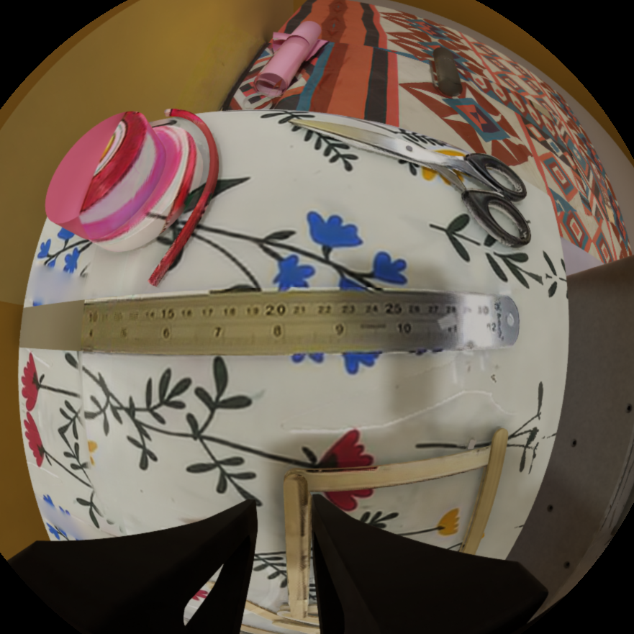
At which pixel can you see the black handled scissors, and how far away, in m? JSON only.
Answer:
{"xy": [405, 149], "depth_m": 0.120}

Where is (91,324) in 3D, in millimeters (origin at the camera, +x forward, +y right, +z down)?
(100, -119, 2)

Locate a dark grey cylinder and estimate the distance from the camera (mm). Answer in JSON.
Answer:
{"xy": [455, 88], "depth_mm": 374}

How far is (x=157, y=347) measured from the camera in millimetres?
102

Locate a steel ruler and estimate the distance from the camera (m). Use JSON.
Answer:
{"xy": [95, 319], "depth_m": 0.100}

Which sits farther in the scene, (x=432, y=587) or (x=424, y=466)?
(x=424, y=466)

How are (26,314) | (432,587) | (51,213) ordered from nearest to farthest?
(432,587) → (51,213) → (26,314)

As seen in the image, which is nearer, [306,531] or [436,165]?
[306,531]

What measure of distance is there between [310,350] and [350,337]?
0.058 ft

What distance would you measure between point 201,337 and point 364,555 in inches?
3.94

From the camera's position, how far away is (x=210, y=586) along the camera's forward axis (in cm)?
8.4

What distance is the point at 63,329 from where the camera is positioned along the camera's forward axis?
0.321 feet

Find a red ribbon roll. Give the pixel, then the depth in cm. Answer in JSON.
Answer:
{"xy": [124, 145], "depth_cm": 7.8}

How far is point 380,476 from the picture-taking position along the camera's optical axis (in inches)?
3.90

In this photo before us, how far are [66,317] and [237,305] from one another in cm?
11.1

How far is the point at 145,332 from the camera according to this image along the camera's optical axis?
0.10 meters

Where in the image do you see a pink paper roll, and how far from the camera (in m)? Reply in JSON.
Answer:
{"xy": [293, 46], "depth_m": 0.314}

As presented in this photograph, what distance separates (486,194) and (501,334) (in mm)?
80

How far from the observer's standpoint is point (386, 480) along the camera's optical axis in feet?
0.32

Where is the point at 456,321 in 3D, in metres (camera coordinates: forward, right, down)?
(0.112, 0.067, 0.001)

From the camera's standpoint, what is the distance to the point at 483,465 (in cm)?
10.2

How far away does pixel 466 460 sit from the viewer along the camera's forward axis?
0.10 metres

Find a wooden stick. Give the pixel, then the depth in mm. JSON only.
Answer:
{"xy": [299, 550], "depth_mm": 88}
